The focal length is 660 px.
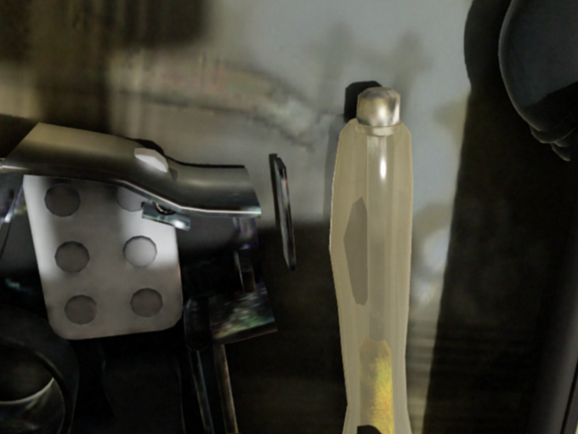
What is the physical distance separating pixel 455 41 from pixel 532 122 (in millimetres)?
21

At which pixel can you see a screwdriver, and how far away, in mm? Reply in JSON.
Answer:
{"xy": [386, 169], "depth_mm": 110}

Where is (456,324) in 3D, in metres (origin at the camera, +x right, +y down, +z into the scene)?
(0.036, 0.023, 0.140)

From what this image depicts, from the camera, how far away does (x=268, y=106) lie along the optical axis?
0.12 m

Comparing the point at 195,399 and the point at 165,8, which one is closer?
the point at 165,8

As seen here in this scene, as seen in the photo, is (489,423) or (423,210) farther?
(489,423)

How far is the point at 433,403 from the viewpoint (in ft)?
0.48

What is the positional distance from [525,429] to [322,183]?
5.5 cm

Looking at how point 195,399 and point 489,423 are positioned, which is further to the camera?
point 489,423

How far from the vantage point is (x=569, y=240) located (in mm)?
95

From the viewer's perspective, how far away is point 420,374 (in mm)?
144

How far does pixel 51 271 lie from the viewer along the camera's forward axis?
0.11 m

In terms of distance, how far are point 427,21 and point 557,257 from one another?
47 mm

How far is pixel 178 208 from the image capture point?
0.320 feet

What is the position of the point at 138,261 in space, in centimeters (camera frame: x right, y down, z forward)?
(-2.6, 0.8, 11.1)

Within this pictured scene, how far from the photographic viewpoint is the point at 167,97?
114 millimetres

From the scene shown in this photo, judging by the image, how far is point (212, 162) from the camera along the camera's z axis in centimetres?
12.0
